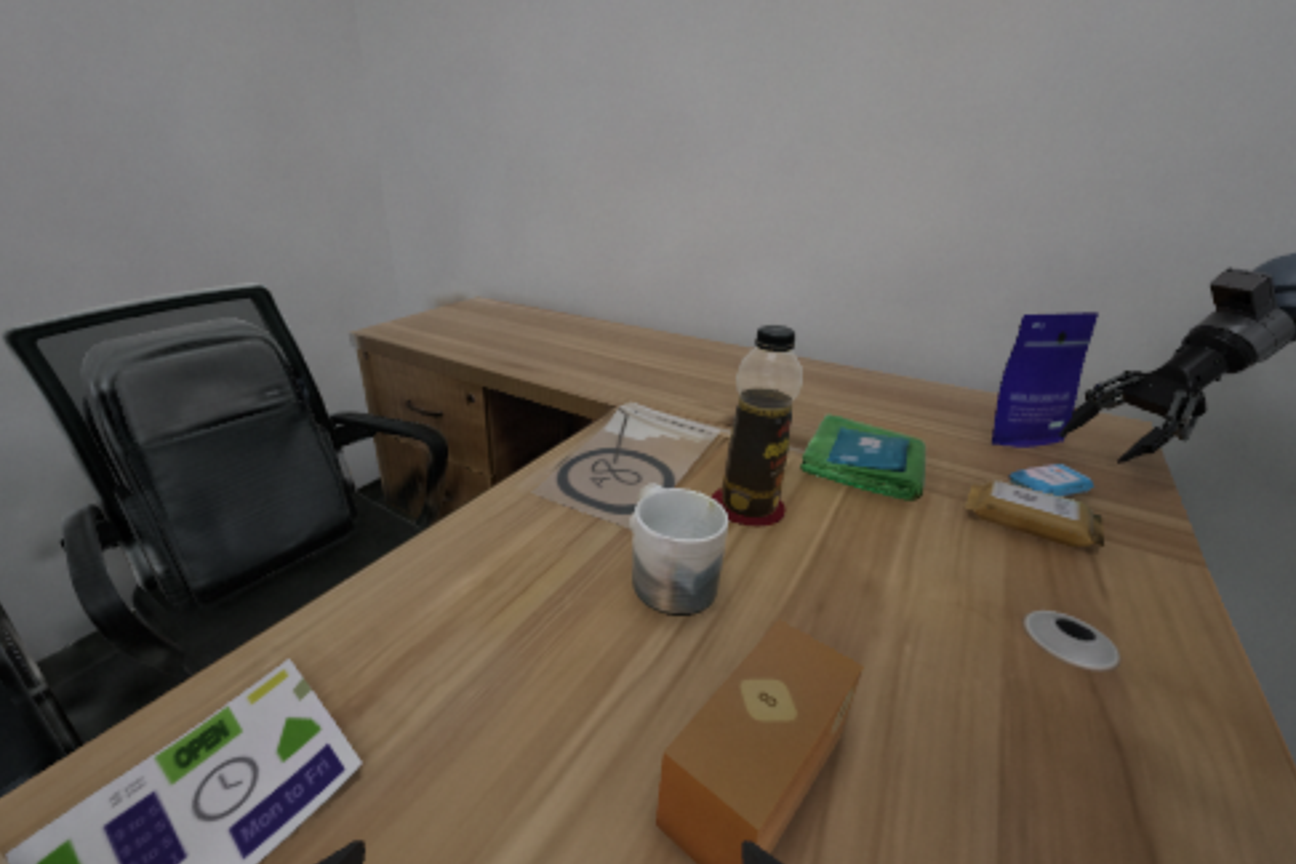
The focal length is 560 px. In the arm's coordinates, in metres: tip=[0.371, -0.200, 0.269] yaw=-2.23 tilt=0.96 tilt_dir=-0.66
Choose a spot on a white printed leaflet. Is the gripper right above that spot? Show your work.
White printed leaflet: at (102, 862)
Going straight down, the gripper lands: below the picture
Offset right in the picture ≈ -0.301 m
Offset up in the picture ≈ 0.120 m
Picture right, in the arm's axes = (cos(yaw), sin(yaw)) = (cos(-2.23), sin(-2.23)) = (-0.612, -0.790)
Picture up, in the arm's axes = (-sin(yaw), cos(yaw)) = (0.790, -0.612)
Move = offset right · picture right + offset up · picture up = -0.301 · (-0.612, -0.790) + 0.120 · (0.790, -0.612) = (0.279, 0.164) m
New position = tip + move = (0.371, -0.200) + (0.279, 0.164) = (0.650, -0.036) m
Length of the move = √(0.279² + 0.164²) = 0.324 m
Lined up (within 0.02 m)? 0.324 ≥ 0.02, so no
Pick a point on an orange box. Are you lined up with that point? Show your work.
Orange box: at (708, 793)
Going straight down, the gripper lands: below the picture
Offset right in the picture ≈ 0.081 m
Offset up in the picture ≈ 0.119 m
Picture right, in the arm's axes = (cos(yaw), sin(yaw)) = (cos(-2.23), sin(-2.23)) = (-0.612, -0.790)
Picture up, in the arm's axes = (-sin(yaw), cos(yaw)) = (0.790, -0.612)
Move = offset right · picture right + offset up · picture up = 0.081 · (-0.612, -0.790) + 0.119 · (0.790, -0.612) = (0.044, -0.137) m
New position = tip + move = (0.371, -0.200) + (0.044, -0.137) = (0.415, -0.337) m
Length of the move = √(0.044² + (-0.137)²) = 0.144 m
Lined up (within 0.02 m)? 0.144 ≥ 0.02, so no
